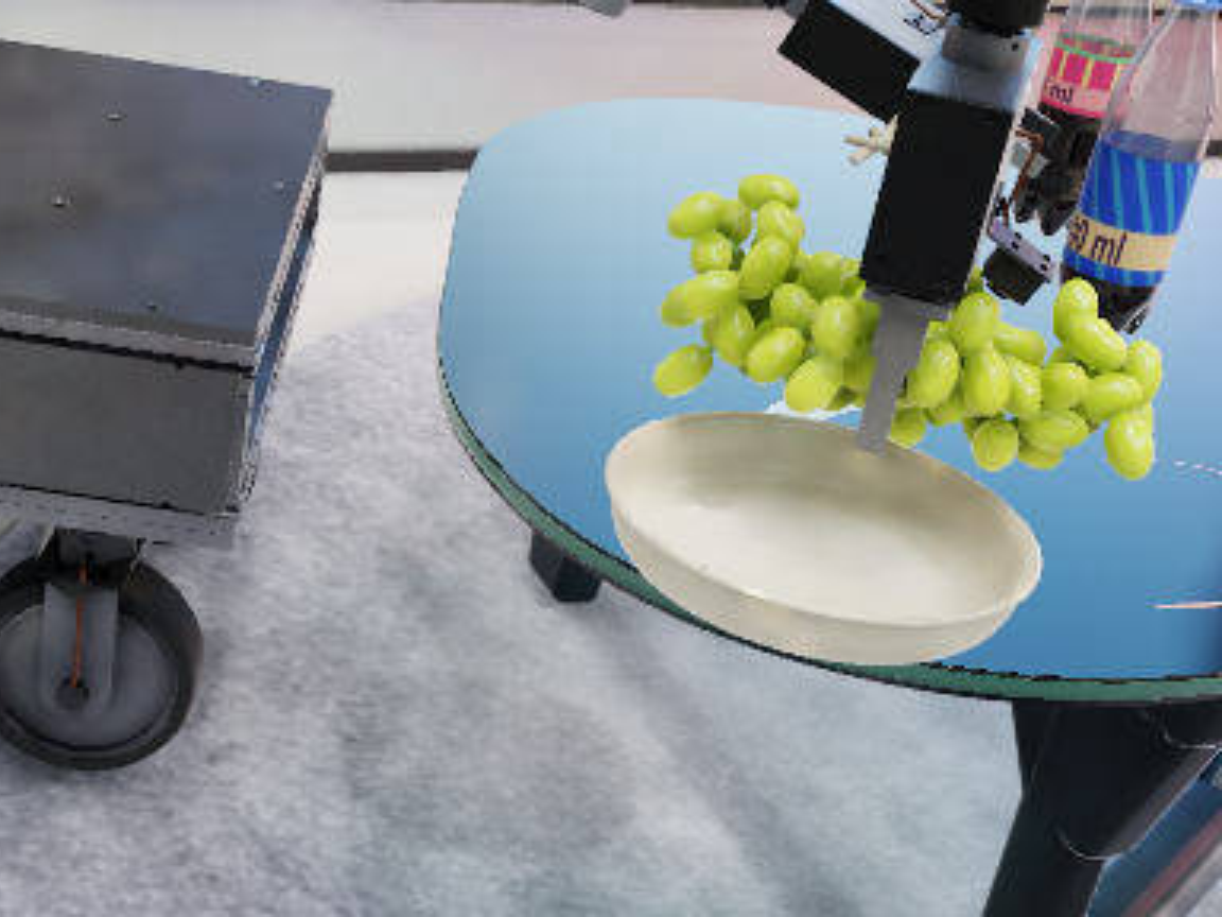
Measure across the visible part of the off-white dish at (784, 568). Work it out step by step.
True size ≈ 19.3 cm
Edges: (604, 468), (1014, 605)
Apparent size = √((1014 − 604)² + (605 − 468)²) = 432 px
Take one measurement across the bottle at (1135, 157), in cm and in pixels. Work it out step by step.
True size ≈ 6.3 cm
Edges: (1095, 144), (1196, 177)
Apparent size = √((1196 − 1095)² + (177 − 144)²) = 106 px
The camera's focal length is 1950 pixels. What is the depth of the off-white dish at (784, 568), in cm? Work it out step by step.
Distance from the camera = focal length × true size / apparent size = 1950 × 19.3 / 432 = 87.1 cm
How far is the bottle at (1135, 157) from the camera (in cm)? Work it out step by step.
Distance from the camera = focal length × true size / apparent size = 1950 × 6.3 / 106 = 115.9 cm
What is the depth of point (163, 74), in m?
1.491
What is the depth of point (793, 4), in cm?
124.5
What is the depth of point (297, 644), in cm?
149.9
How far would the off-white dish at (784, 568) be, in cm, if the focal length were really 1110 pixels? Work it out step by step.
Distance from the camera = focal length × true size / apparent size = 1110 × 19.3 / 432 = 49.6 cm
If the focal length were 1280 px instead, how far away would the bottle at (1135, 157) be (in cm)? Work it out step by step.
Distance from the camera = focal length × true size / apparent size = 1280 × 6.3 / 106 = 76.1 cm
